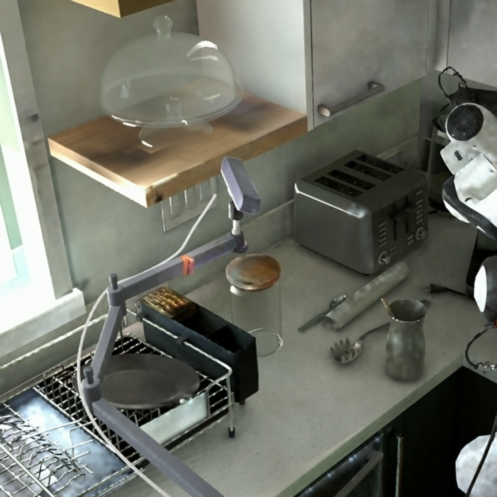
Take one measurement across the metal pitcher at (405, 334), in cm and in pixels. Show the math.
Real size ≈ 17.5 cm
Edge pixels: (404, 380), (407, 298)
Size in pixels = √((407 − 404)² + (380 − 298)²) = 82 px
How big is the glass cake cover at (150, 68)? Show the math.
Real size ≈ 24.4 cm
Edge pixels: (101, 68), (233, 68)
Size in pixels = 233 − 101 = 132 px
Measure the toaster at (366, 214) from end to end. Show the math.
Real size ≈ 36.5 cm
Edge pixels: (294, 188), (427, 236)
Size in pixels = √((427 − 294)² + (236 − 188)²) = 141 px
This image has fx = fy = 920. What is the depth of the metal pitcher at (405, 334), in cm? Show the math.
Depth = focal length × real size / size in pixels = 920 × 17.5 / 82 = 196.3 cm
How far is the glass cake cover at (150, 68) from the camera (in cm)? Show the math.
Depth = focal length × real size / size in pixels = 920 × 24.4 / 132 = 170.1 cm
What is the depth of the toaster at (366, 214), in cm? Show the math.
Depth = focal length × real size / size in pixels = 920 × 36.5 / 141 = 238.2 cm
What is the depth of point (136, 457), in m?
1.749
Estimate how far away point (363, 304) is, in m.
2.170
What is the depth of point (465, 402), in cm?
212.9
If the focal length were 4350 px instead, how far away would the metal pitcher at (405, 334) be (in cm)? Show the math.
Depth = focal length × real size / size in pixels = 4350 × 17.5 / 82 = 928.4 cm
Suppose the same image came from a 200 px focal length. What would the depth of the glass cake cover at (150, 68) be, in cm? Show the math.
Depth = focal length × real size / size in pixels = 200 × 24.4 / 132 = 37.0 cm
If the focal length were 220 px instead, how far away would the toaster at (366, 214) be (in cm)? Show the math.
Depth = focal length × real size / size in pixels = 220 × 36.5 / 141 = 57.0 cm
